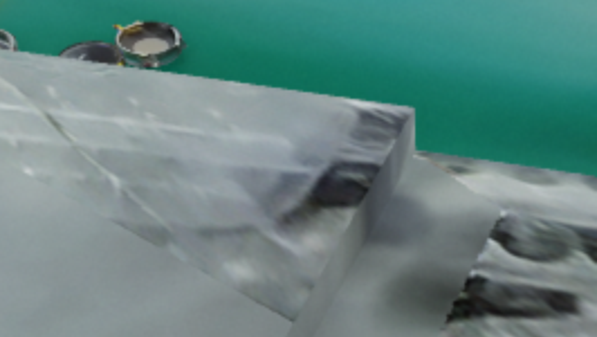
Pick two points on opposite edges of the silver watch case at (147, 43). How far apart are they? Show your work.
True span ≈ 5.0 cm
Endpoints: (115, 43), (186, 43)
Apparent span = 186 - 115 = 71 px
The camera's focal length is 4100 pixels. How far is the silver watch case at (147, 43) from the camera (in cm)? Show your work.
Depth = focal length · true span / apparent span = 4100 · 5.0 / 71 = 288.7 cm
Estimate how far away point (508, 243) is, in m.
2.595
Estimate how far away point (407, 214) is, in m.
2.636
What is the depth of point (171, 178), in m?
2.639
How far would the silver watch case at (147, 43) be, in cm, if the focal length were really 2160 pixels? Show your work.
Depth = focal length · true span / apparent span = 2160 · 5.0 / 71 = 152.1 cm
